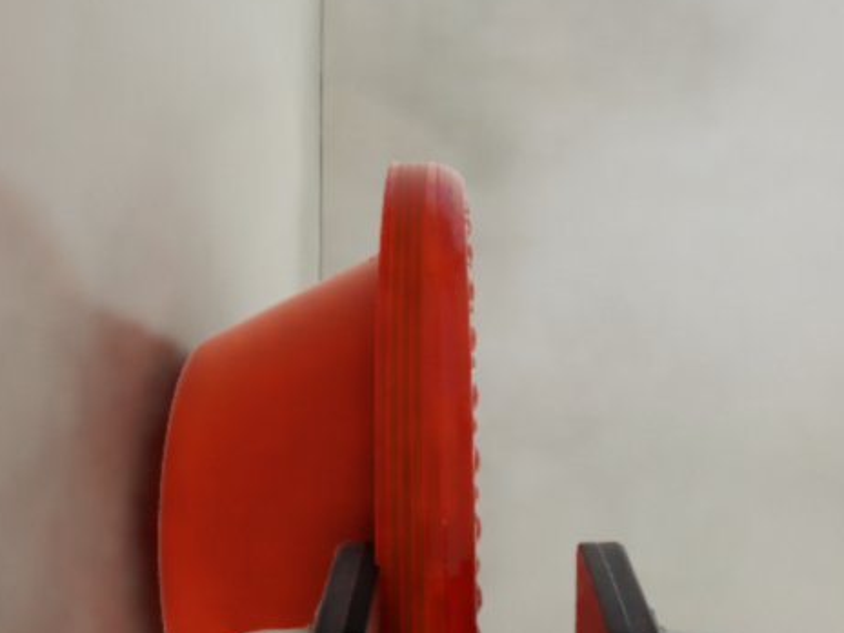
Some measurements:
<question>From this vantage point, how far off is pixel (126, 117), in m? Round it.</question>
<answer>0.19</answer>
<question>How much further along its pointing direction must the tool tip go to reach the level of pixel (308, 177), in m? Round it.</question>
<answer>0.24</answer>
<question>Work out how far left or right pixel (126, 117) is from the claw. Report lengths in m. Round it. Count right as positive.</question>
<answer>-0.06</answer>
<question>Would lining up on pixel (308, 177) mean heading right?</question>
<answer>No.</answer>
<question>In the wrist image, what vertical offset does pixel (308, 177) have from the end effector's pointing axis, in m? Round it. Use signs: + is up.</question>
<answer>0.06</answer>
